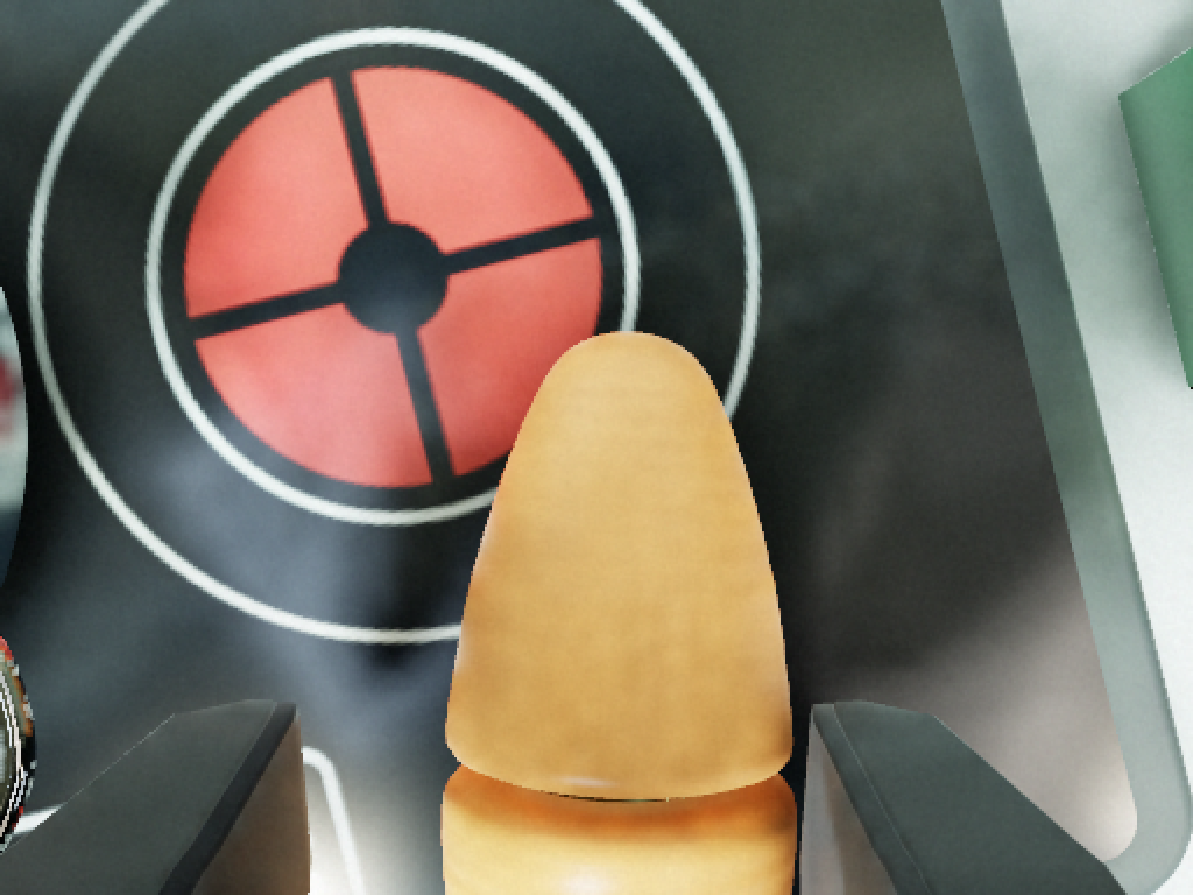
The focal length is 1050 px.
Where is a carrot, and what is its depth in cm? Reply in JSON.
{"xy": [641, 481], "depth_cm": 10.1}
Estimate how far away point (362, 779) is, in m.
0.132
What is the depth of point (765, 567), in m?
0.107
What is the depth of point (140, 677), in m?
0.132
